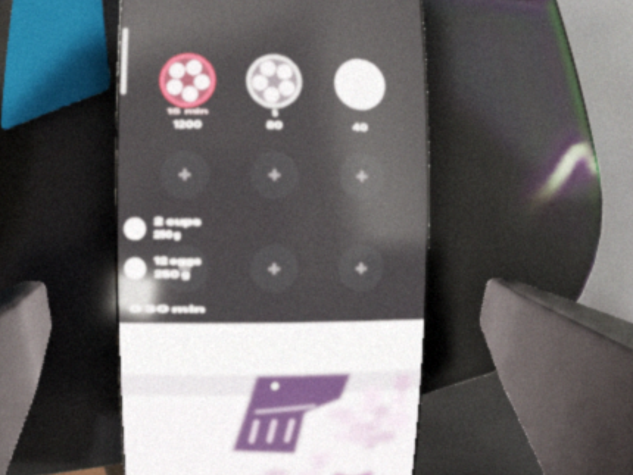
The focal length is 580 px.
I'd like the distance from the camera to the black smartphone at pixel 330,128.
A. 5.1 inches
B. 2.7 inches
A
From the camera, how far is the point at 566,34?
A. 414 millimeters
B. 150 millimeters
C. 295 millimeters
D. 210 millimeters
B
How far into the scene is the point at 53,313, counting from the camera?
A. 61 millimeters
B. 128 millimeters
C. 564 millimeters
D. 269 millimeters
B
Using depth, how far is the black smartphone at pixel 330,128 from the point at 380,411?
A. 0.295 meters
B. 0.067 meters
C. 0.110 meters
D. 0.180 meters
B
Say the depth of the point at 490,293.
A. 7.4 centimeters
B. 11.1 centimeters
B
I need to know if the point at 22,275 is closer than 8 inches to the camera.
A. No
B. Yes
B
